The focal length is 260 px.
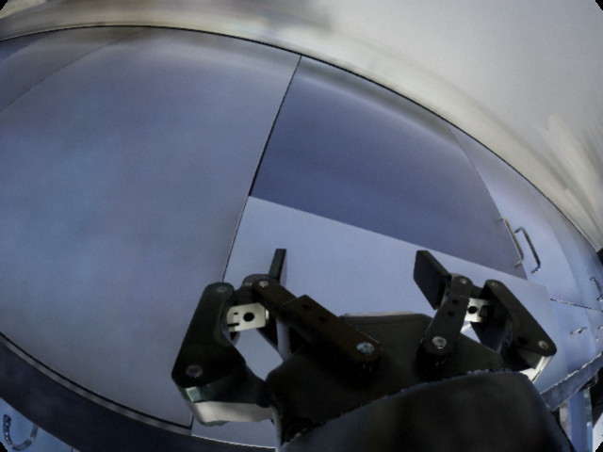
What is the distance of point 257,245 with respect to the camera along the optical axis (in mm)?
170

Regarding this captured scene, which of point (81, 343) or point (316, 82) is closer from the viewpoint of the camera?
point (81, 343)

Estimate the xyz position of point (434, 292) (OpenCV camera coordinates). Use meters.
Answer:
(0.073, 0.037, 0.124)

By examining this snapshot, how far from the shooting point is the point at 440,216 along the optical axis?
331mm

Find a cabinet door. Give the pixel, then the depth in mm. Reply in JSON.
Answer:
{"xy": [81, 47], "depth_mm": 355}

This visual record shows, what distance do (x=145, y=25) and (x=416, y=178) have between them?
0.875m

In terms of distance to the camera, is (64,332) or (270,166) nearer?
(64,332)

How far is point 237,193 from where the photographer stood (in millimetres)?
235

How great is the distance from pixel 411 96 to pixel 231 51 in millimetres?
548

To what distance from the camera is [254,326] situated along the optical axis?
10.9 centimetres

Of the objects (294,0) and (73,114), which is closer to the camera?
(73,114)

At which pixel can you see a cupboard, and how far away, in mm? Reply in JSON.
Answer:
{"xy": [520, 201], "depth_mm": 577}

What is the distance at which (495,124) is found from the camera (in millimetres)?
691

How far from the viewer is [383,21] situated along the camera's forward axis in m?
0.518

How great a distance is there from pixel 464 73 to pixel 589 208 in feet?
4.592

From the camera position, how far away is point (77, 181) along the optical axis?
17.9 centimetres

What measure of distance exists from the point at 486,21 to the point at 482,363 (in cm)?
89.5

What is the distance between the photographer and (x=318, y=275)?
17.1 cm

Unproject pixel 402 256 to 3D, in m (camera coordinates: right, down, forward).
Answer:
(0.088, 0.026, 0.208)
